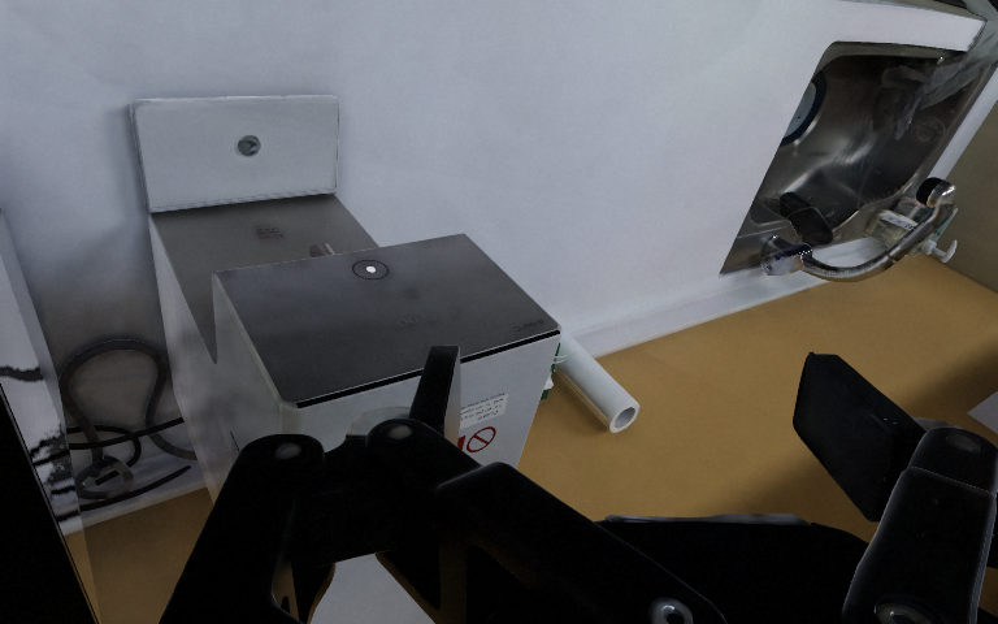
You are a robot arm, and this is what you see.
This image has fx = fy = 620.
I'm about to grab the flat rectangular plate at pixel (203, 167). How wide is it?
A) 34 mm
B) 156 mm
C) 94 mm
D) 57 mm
C
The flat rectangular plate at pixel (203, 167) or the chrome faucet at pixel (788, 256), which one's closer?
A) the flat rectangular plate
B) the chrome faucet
A
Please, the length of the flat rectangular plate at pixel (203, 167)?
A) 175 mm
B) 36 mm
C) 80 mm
A
